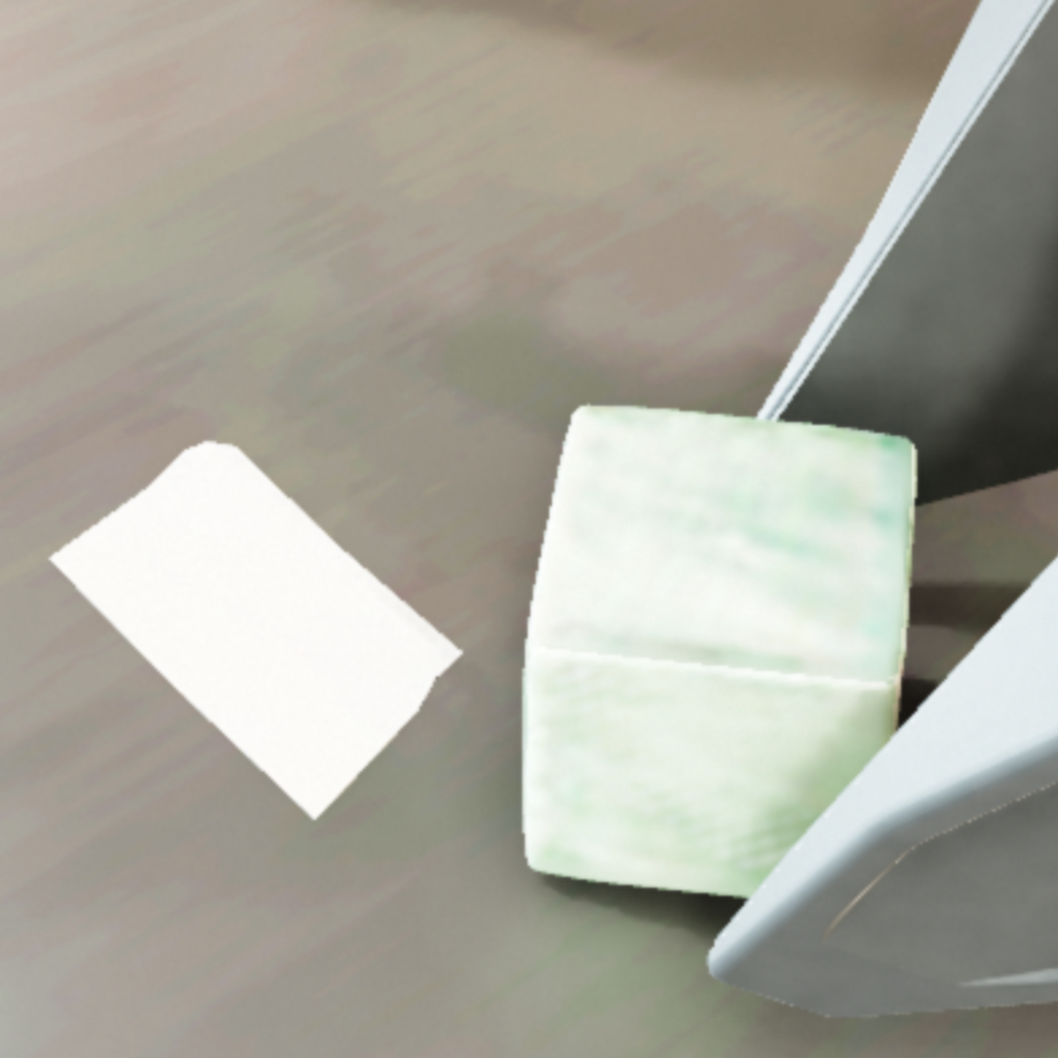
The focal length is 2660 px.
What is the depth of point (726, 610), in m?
0.210
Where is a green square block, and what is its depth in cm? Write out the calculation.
Pixel: (694, 745)
Edges: (690, 890), (739, 417)
Apparent size = √((739 − 690)² + (890 − 417)²) = 476 px
Real size ≈ 4.0 cm
Depth = focal length × real size / apparent size = 2660 × 4.0 / 476 = 22.4 cm
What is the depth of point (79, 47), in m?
0.311
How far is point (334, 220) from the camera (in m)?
0.290
